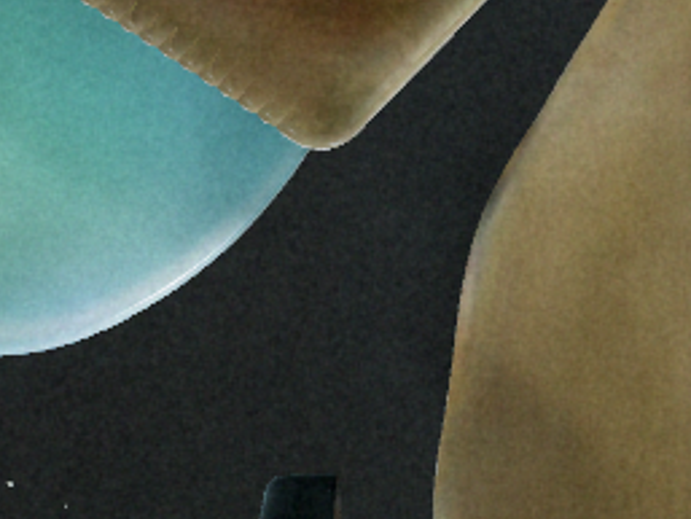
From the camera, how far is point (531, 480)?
Roughly 20.3 centimeters.
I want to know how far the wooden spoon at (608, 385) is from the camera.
About 20.8 centimeters.
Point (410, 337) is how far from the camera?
Roughly 51.5 centimeters from the viewpoint.
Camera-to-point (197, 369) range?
Roughly 53.0 centimeters from the viewpoint.
